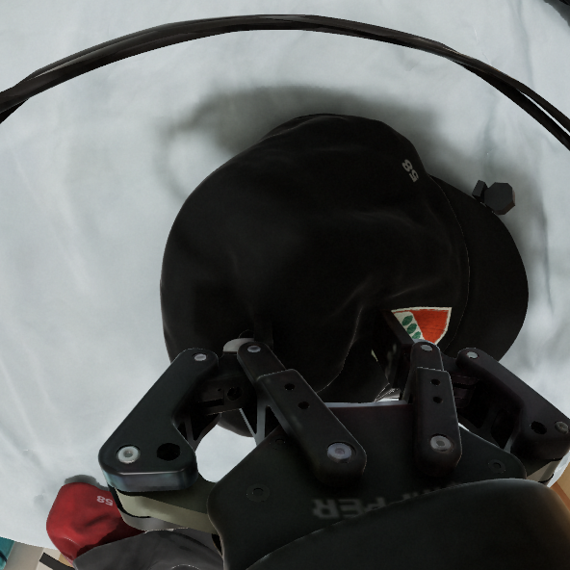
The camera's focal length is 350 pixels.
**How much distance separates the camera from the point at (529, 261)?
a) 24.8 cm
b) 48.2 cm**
a) 24.8 cm

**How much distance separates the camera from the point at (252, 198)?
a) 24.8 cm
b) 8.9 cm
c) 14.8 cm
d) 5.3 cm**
c) 14.8 cm

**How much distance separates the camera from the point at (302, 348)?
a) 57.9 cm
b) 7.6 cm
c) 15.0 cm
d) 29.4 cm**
c) 15.0 cm

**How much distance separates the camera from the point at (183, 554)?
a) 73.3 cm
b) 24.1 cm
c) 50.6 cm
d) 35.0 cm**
b) 24.1 cm

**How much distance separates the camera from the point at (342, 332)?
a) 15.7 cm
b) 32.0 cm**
a) 15.7 cm

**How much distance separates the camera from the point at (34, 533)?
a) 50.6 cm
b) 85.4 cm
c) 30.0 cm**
c) 30.0 cm

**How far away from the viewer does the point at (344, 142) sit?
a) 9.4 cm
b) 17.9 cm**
b) 17.9 cm

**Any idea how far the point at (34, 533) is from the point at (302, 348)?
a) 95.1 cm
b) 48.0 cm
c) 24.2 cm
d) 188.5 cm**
b) 48.0 cm

